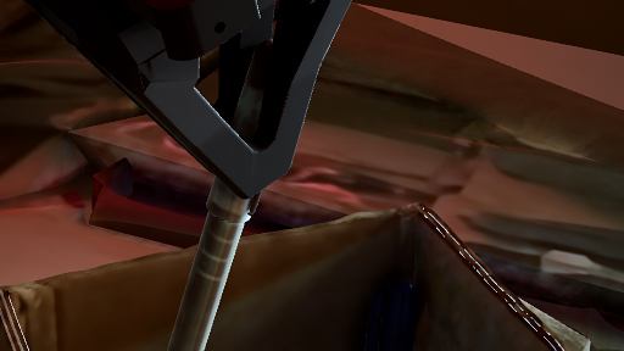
[request] Tell me the distance from the viewpoint to the grey capped pen at 189,323.
(a) 0.485 m
(b) 0.236 m
[reply] a
[request] From this vantage point, how far off is the dark blue pen at 394,332?
(a) 0.544 m
(b) 0.315 m
[reply] a
[request] Is the surface at 528,12 at a shallower depth than the surface at 461,218?
(a) No
(b) Yes
[reply] a
[request] Is the surface at 422,162 out past 1.2 m from the camera?
(a) No
(b) Yes
[reply] a
[request] I want to know how far the surface at 433,4 is from the camera.
(a) 3.298 m
(b) 1.563 m
(c) 0.740 m
[reply] b
[request] What distance is the surface at 367,117 from the camera at?
(a) 0.424 m
(b) 0.911 m
[reply] b
